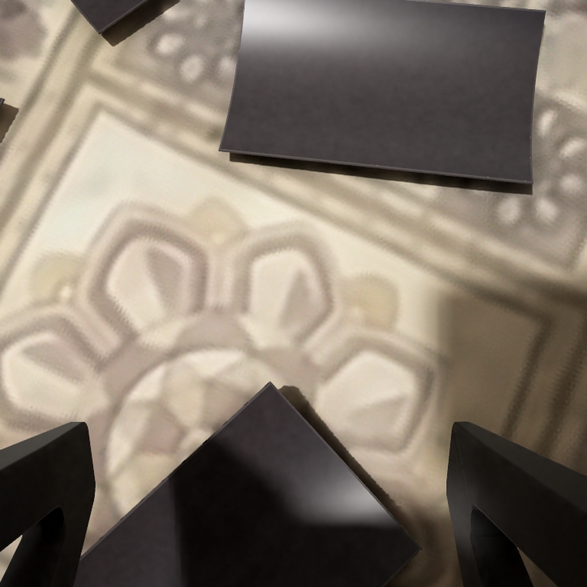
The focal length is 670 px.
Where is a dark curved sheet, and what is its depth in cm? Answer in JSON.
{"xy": [306, 62], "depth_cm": 18.3}
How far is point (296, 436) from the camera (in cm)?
15.1
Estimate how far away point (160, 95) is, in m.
0.185
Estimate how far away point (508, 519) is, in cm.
8.2
